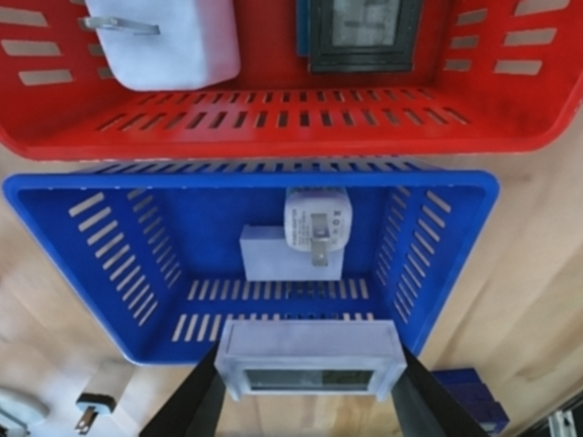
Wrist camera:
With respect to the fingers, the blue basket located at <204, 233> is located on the left.
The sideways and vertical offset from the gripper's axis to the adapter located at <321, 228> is zero centimetres right and four centimetres up.
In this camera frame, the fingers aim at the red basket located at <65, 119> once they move up.
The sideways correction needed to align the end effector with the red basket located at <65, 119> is eight centimetres left.
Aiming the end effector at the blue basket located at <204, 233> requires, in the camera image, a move up.
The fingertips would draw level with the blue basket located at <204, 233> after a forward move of seven centimetres.
